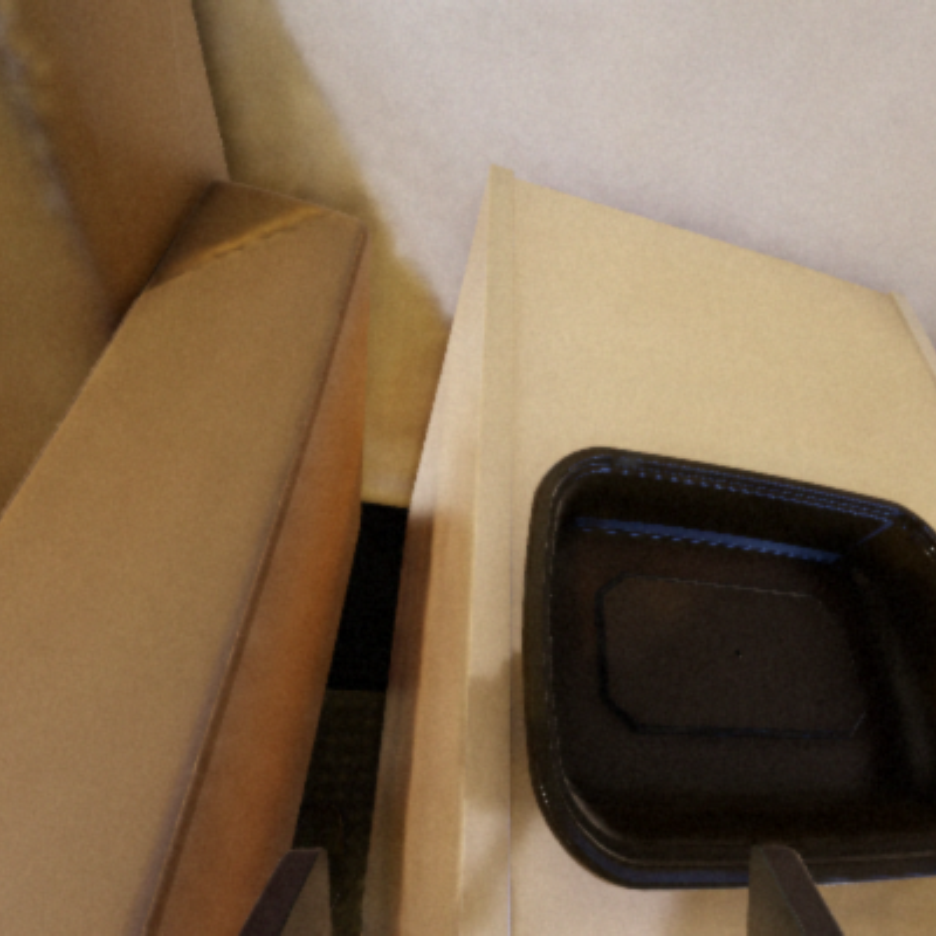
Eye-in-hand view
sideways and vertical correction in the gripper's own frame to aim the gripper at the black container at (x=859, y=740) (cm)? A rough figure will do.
It's 15 cm to the right and 6 cm down in the gripper's frame.
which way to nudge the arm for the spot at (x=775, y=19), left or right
Right, as far as I can tell.
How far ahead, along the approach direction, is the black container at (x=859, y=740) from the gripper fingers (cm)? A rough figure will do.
Close to 13 cm.
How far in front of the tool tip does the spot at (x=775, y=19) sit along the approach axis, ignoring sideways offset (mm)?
224 mm or so.
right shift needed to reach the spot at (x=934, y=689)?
Yes
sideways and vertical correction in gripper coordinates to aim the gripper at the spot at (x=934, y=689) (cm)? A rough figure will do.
The alignment correction needed for the spot at (x=934, y=689) in the gripper frame is 19 cm to the right and 4 cm down.
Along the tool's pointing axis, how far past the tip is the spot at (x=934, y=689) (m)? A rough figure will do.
About 0.13 m, forward only.
